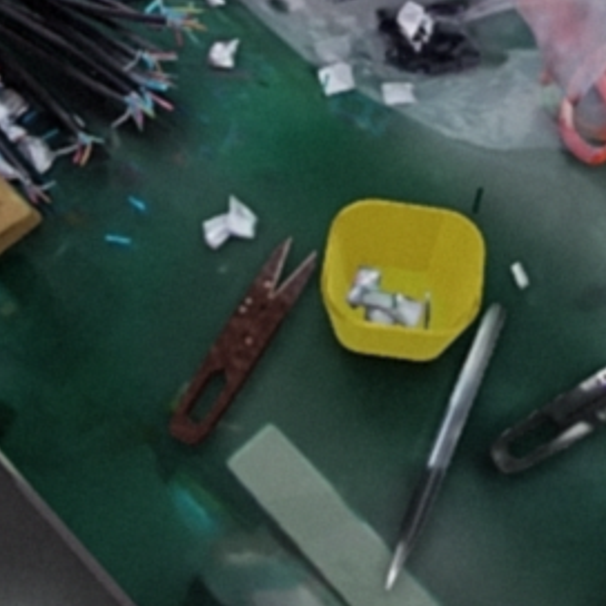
Between the surface at (228, 375) and the surface at (38, 168), the more distant from the lens is the surface at (38, 168).
The Euclidean distance from the yellow tub seen at (440, 243) to the surface at (18, 555) measures 574 mm.
The distance between the camera and the yellow tub seen at (440, 243) comes out to 244 mm.
Measured from the camera, the surface at (399, 555) is 224 mm away.
